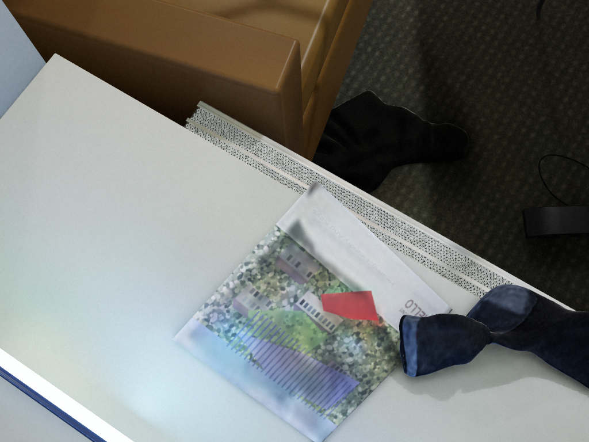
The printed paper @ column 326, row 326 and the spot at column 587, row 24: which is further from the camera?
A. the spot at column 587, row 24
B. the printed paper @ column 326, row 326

A

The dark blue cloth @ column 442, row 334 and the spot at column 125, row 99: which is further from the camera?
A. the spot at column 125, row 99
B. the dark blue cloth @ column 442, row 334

A

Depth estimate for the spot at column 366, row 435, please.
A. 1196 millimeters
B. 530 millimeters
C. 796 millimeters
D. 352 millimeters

C

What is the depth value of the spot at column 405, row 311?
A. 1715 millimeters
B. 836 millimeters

B

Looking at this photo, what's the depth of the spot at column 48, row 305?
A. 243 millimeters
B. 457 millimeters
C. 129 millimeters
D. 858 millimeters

D

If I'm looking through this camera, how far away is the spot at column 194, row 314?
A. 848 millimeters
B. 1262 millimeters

A

